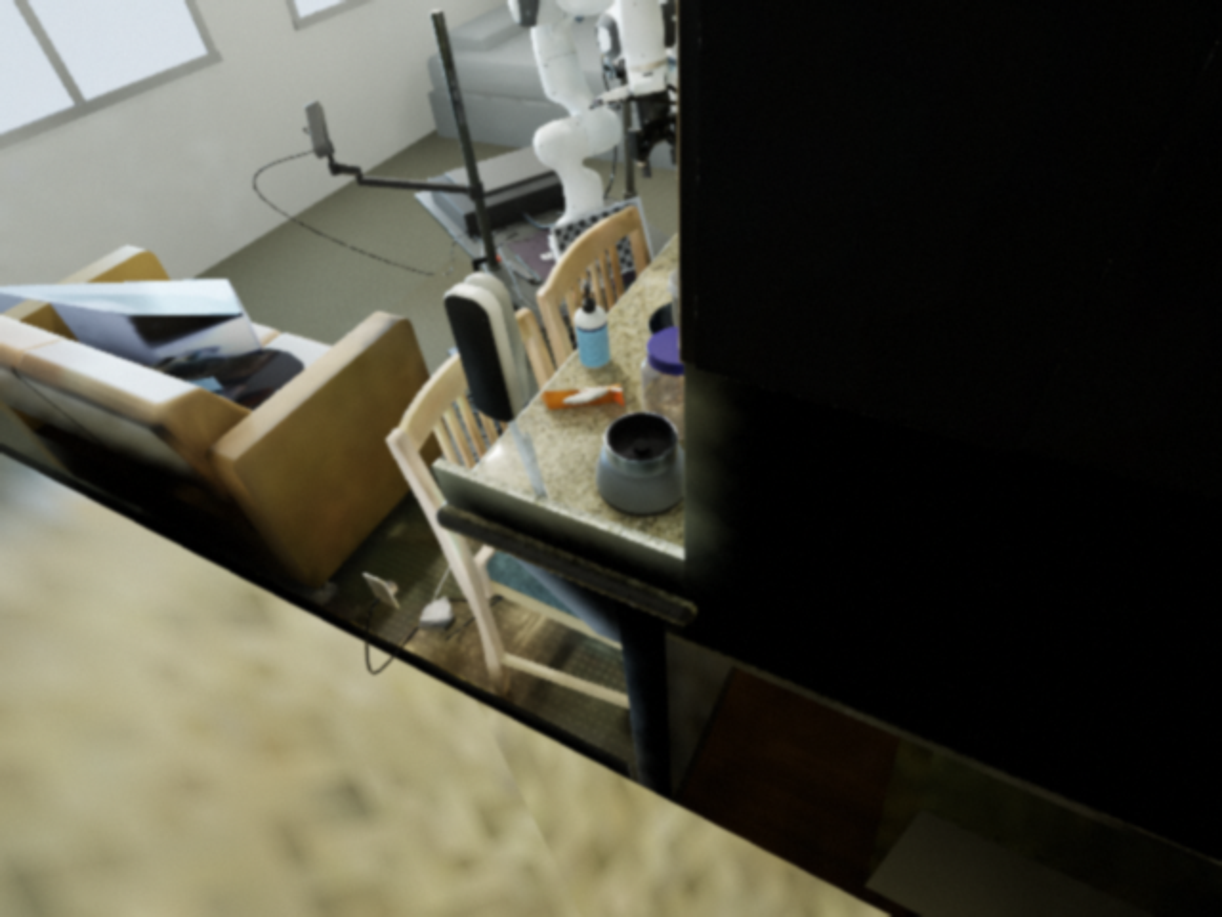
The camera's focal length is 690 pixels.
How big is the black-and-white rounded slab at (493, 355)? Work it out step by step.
True size ≈ 20.7 cm
Endpoints: (469, 275), (513, 422)
Apparent size = sqrt((513 - 469)^2 + (422 - 275)^2) = 153 px
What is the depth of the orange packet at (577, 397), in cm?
138.0
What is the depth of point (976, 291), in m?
0.537
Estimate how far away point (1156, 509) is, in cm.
59.1
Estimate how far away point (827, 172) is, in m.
0.531
